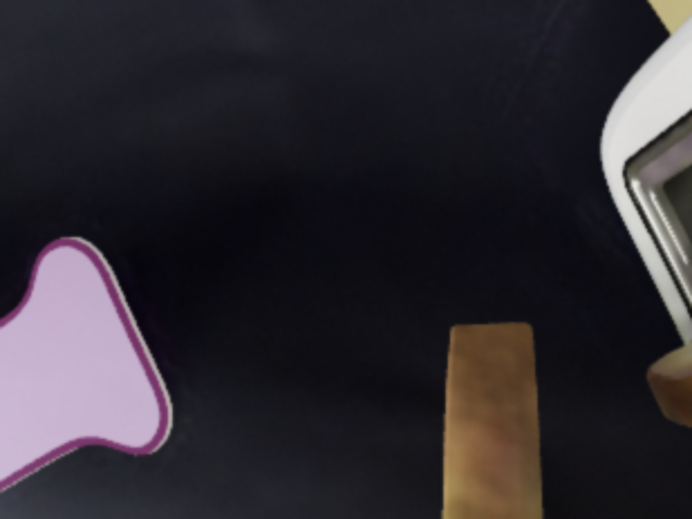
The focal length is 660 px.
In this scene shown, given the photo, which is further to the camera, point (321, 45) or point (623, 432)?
point (321, 45)

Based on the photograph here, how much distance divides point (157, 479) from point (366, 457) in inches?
5.91

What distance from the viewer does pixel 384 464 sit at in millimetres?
412

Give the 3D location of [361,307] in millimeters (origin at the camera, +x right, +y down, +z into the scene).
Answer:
(10, 32, 436)

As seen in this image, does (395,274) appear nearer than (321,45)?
Yes

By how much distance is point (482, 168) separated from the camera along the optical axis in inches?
19.71

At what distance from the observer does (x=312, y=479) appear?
0.413 meters

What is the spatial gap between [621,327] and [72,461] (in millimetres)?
405

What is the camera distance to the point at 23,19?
0.536 metres

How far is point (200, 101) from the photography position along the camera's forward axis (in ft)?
1.678

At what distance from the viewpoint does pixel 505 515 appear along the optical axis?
0.102 metres

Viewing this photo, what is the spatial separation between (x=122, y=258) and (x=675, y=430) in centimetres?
40.3

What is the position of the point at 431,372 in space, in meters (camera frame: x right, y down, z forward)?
(0.055, 0.074, 0.424)

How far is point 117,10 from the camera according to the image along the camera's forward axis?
541 mm

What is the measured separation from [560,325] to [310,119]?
249 millimetres

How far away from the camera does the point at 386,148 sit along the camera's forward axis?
505 millimetres
